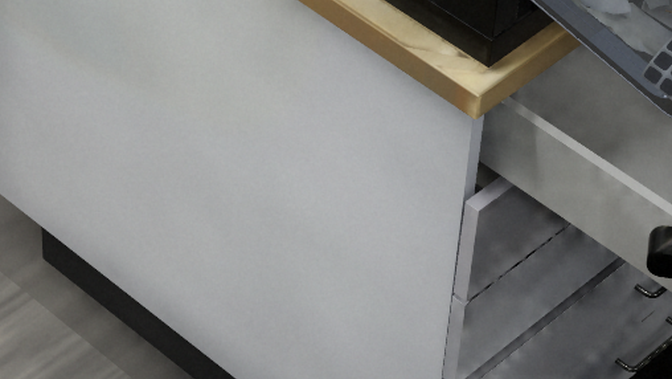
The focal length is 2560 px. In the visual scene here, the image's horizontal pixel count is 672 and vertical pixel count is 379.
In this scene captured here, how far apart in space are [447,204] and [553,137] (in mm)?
176

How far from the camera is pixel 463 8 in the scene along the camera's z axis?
249.6 centimetres

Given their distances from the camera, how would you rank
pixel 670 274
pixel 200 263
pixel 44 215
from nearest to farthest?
pixel 670 274 < pixel 200 263 < pixel 44 215

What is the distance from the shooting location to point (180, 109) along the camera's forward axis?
296.3 cm

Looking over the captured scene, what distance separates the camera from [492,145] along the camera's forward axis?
2.628 metres

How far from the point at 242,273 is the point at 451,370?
1.125 ft

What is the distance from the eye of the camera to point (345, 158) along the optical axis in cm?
277.1

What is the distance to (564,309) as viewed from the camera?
115.72 inches

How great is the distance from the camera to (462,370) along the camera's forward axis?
9.275 ft

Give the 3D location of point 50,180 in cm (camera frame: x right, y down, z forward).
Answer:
(-36.5, -1.1, 327.6)

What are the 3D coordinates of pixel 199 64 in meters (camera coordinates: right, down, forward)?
(-0.154, -0.141, 2.887)

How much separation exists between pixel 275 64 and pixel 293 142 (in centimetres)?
10.0

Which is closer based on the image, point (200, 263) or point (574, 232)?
point (574, 232)

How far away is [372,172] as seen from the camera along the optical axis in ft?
9.017

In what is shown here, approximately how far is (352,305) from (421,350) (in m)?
0.106

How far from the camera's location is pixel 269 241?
2.970 m

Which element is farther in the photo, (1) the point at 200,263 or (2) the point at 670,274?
(1) the point at 200,263
